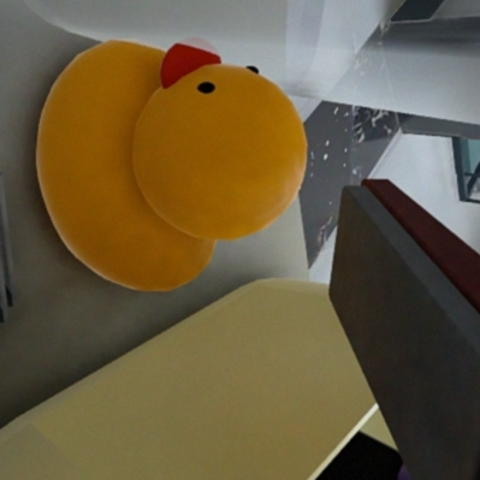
How far away along the pointing direction is the surface at x=138, y=268 from the gripper fingertips? Answer: 21 millimeters.
What move do the gripper fingers need, in their own frame, to reach the surface at x=82, y=140? Answer: Left by 16 millimeters, up by 9 millimeters, forward by 20 millimeters.
how much left or right till im lined up with the surface at x=112, y=248 Answer: Left by 12 millimeters.
how far forward must the claw go to be level with the surface at x=112, y=248 Answer: 19 millimeters.
Teleop question: on the wrist feed, do I drive up or down to aim at the surface at x=112, y=248? Answer: Down.
What's the sideways correction so the jaws line up with the surface at x=138, y=268? Answer: Left by 7 millimeters.
